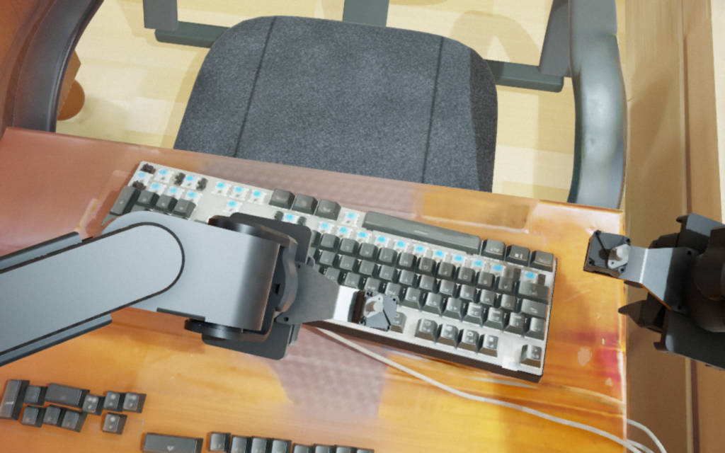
The distance separating the black chair armrest at (590, 35) and the black space bar keycap at (370, 218) is roughly thirty-eight centimetres.
Seen from the camera, the grey cable at (366, 351) lies at a depth of seventy-one centimetres.
The estimated depth of the black space bar keycap at (370, 218) from the camera is seventy-six centimetres.
